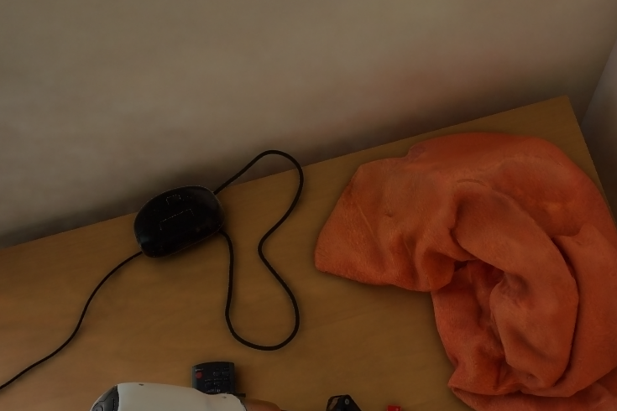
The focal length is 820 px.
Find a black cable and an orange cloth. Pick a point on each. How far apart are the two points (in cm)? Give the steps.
Black cable: at (296, 196), depth ≈ 102.6 cm
Orange cloth: at (555, 348), depth ≈ 87.6 cm
Gap across the image ≈ 34.0 cm
Depth gap = 102.6 − 87.6 = 15.0 cm
Straight-line distance = √(gap across the image² + depth gap²) = √(34.0² + 15.0²) = 37.2 cm
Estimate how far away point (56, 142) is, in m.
0.890
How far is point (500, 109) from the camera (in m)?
1.122
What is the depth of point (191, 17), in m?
0.757
